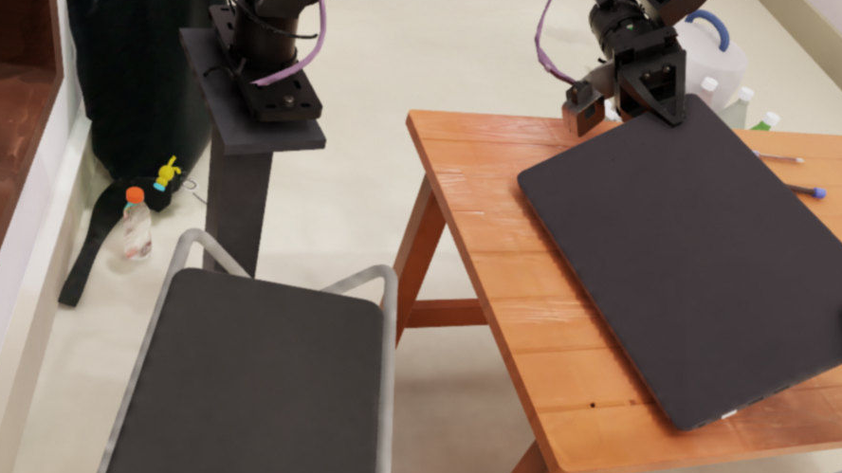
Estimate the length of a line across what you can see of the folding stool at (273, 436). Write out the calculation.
True size: about 23.4 cm
Edges: (111, 430), (391, 441)
Apparent size = sqrt((391 - 111)^2 + (441 - 430)^2) = 280 px
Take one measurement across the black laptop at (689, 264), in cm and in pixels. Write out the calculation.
True size: about 21.0 cm
Edges: (603, 320), (796, 196)
Apparent size = sqrt((796 - 603)^2 + (320 - 196)^2) = 229 px
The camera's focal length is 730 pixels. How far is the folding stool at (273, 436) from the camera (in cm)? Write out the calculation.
Depth = focal length * true size / apparent size = 730 * 23.4 / 280 = 61.0 cm
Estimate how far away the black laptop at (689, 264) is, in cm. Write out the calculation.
Depth = focal length * true size / apparent size = 730 * 21.0 / 229 = 66.9 cm
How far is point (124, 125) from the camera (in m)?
1.20
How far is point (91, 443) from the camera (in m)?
0.95
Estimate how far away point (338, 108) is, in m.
1.60
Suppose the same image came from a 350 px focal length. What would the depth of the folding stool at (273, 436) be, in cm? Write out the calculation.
Depth = focal length * true size / apparent size = 350 * 23.4 / 280 = 29.2 cm
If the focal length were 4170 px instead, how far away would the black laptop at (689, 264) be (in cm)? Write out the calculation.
Depth = focal length * true size / apparent size = 4170 * 21.0 / 229 = 382.4 cm
